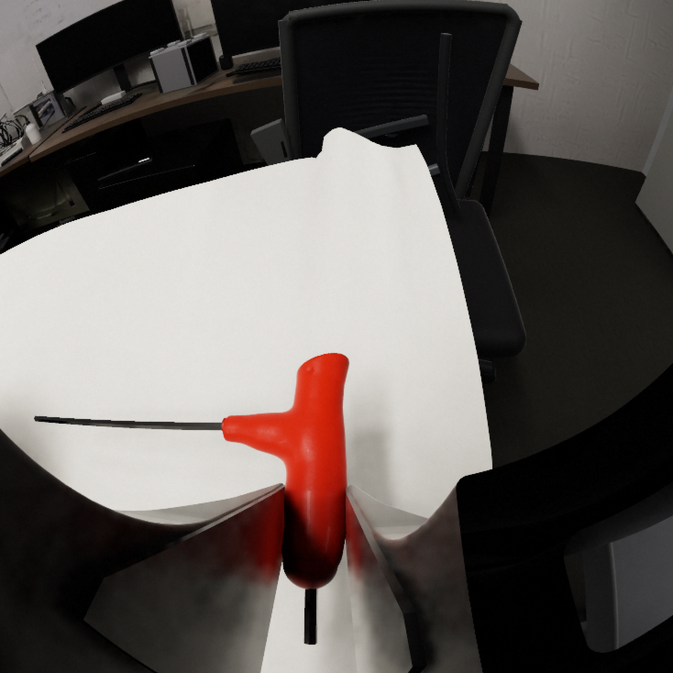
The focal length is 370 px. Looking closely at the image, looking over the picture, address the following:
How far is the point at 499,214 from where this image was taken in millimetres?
1557

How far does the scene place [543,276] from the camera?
1314 millimetres

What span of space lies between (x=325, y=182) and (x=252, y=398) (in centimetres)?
15.0

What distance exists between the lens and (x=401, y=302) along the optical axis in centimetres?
18.9

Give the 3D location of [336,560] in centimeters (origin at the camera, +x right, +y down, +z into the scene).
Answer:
(0.0, 6.0, 8.5)

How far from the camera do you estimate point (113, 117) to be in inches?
44.99

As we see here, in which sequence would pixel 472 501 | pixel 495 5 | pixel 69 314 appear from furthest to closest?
1. pixel 495 5
2. pixel 69 314
3. pixel 472 501

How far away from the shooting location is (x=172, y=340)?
0.624 feet

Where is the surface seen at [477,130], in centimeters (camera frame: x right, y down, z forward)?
(31.7, -46.8, 69.5)

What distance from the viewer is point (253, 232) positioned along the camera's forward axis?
21.2cm

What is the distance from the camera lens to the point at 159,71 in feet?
3.624

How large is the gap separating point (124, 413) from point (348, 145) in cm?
23.1

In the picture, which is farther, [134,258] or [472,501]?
[134,258]

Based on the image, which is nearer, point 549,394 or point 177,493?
point 177,493

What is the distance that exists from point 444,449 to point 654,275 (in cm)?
188.9

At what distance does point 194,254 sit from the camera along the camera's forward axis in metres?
0.207

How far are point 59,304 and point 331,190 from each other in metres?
0.217
